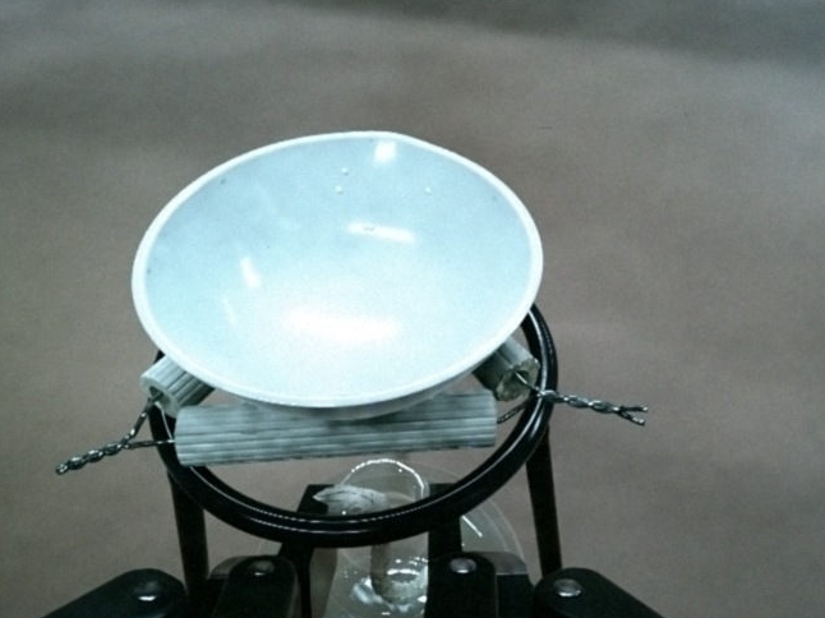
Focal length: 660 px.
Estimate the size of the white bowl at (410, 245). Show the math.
True size ≈ 6.5 cm
Opposite edges: (131, 275), (541, 275)
Apparent size = 541 - 131 = 410 px
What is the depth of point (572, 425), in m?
0.280
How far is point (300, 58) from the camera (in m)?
0.521
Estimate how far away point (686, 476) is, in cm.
26.4
